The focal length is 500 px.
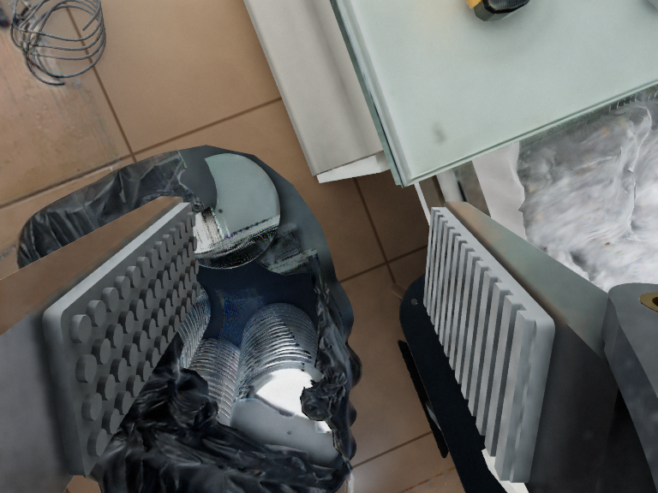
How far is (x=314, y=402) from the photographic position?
0.61 metres

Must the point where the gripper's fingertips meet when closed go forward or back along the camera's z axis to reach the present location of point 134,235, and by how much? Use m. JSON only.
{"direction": "back", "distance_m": 0.029}

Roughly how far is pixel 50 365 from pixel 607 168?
1.090 feet

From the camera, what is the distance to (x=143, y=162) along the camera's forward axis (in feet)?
2.01

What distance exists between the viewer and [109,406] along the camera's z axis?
6.6 cm

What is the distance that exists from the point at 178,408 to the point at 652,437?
1.941ft

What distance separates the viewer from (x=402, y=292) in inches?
34.67

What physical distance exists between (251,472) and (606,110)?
0.52 m

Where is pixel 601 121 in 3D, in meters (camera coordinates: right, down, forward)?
(0.169, -0.077, 0.312)

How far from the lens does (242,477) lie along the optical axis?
608 mm

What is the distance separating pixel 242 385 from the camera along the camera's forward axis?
2.207ft

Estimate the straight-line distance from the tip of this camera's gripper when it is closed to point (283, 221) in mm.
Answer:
560

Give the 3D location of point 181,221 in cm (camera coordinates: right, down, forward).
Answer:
(-2.9, -0.5, 9.7)

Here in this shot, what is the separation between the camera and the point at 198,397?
23.05 inches

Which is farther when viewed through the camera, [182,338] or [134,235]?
[182,338]

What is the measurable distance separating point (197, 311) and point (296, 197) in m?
0.34

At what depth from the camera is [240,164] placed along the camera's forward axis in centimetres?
62.8

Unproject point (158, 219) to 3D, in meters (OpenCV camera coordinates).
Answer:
(-0.031, -0.005, 0.090)

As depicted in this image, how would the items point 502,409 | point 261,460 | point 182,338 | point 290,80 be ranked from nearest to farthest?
1. point 502,409
2. point 261,460
3. point 182,338
4. point 290,80

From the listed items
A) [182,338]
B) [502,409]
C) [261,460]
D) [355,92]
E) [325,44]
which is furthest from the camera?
[182,338]

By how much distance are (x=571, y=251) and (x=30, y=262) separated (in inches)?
22.88

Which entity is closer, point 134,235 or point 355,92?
point 134,235

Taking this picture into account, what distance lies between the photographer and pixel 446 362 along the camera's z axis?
0.85 meters

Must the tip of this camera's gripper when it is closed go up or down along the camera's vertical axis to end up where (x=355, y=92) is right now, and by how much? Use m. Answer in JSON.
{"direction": "up", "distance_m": 0.132}

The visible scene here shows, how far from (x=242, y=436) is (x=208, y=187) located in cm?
30.9

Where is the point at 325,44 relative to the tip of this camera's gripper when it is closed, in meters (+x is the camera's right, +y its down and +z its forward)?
(0.000, -0.188, 0.355)

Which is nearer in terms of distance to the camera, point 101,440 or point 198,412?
point 101,440
